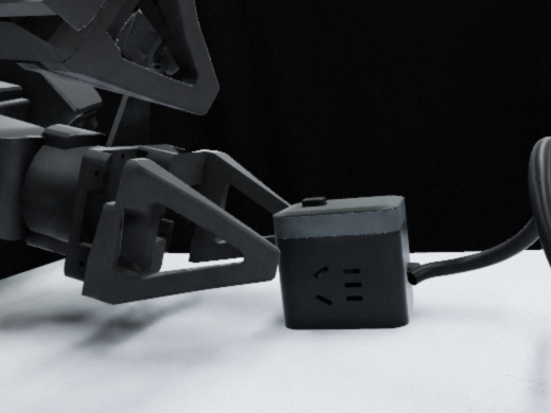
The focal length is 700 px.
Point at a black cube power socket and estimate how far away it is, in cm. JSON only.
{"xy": [352, 238], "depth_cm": 32.5}
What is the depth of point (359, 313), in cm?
32.6
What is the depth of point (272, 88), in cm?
143.4
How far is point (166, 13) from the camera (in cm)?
26.8
